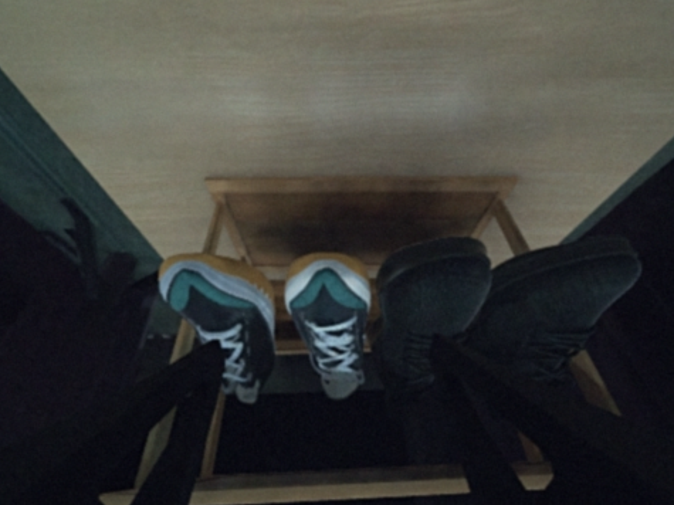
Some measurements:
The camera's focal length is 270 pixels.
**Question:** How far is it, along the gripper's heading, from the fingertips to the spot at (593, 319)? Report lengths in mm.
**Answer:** 98 mm.

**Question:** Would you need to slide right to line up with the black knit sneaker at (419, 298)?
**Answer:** Yep.

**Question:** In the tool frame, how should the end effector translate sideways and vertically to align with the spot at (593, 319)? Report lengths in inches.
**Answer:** 9.5 in to the right / 2.6 in down.

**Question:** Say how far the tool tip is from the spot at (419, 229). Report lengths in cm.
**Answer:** 42.3 cm.

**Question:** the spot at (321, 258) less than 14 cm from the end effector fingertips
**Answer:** Yep.

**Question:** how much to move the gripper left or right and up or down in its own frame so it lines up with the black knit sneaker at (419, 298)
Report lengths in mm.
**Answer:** 75 mm to the right / 36 mm down.

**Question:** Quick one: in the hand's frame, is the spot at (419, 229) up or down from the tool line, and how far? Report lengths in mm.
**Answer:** 72 mm down.

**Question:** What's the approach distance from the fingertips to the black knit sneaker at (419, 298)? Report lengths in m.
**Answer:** 0.092 m.

